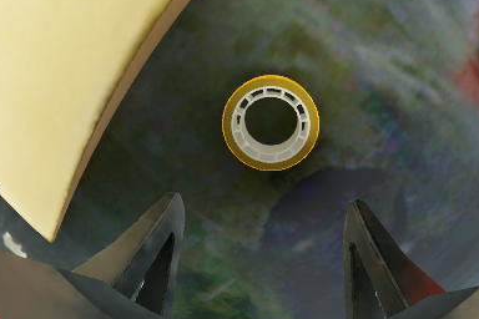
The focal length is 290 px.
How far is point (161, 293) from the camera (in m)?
0.084
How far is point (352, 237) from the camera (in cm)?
9.4
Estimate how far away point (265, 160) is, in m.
0.130
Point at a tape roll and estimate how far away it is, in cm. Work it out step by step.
Position in the image: (301, 148)
Edges: (237, 89), (304, 156)
Size in pixels = √((304 − 237)² + (156 − 89)²) = 95 px
Physical size ≈ 4.2 cm
Distance from the camera = focal length × physical size / size in pixels = 290 × 4.2 / 95 = 12.8 cm
